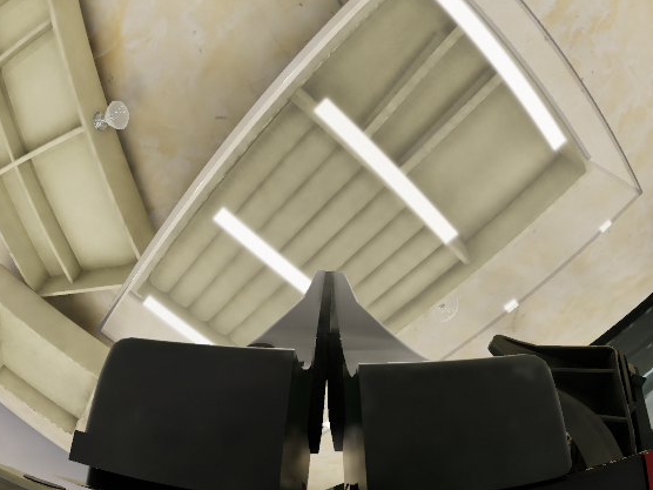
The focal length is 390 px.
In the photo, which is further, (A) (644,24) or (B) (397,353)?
(A) (644,24)

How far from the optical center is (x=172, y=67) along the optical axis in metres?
0.210

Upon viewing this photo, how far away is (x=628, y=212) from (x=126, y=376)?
0.333 metres

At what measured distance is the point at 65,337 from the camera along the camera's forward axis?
0.260m

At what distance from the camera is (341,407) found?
0.080m

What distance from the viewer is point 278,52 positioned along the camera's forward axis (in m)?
0.206

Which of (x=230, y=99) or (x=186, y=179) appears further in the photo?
(x=186, y=179)

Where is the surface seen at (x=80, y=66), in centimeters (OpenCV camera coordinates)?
(-14.8, -10.6, 18.4)

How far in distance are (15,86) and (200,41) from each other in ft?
0.480

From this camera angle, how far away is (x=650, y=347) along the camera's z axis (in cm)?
31.2

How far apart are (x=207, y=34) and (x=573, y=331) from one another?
37.1cm

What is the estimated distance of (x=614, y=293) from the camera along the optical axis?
27.7cm

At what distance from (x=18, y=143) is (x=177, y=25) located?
14.8 cm

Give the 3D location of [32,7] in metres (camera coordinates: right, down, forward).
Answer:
(-0.195, -0.155, 0.171)

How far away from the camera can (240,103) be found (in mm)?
221

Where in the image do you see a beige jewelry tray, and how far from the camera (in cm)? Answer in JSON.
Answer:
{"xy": [52, 364], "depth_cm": 32.3}

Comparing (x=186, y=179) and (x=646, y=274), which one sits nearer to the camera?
(x=186, y=179)

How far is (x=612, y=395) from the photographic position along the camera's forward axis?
15.8 centimetres
